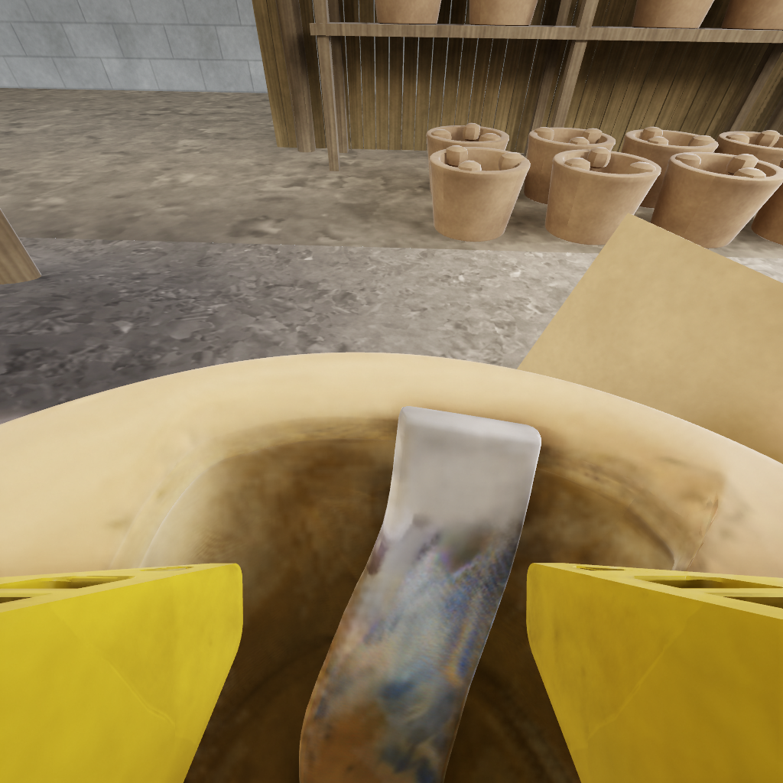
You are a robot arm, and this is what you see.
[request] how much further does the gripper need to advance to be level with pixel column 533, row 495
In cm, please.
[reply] About 6.5 centimeters along the axis.
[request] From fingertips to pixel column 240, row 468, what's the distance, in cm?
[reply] 7.2 centimeters, roughly.
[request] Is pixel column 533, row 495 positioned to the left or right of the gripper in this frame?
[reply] It's right for pixel column 533, row 495.
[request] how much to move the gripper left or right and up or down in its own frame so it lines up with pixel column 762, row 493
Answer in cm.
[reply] The gripper should go 8.9 centimeters to the right and 1.3 centimeters up.
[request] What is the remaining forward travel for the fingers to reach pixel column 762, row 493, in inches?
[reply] 0.8 inches.
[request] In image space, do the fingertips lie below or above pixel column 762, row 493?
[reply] In the picture, the fingertips are below pixel column 762, row 493.
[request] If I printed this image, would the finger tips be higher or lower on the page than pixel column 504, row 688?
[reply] In the image, the finger tips appear higher than pixel column 504, row 688.
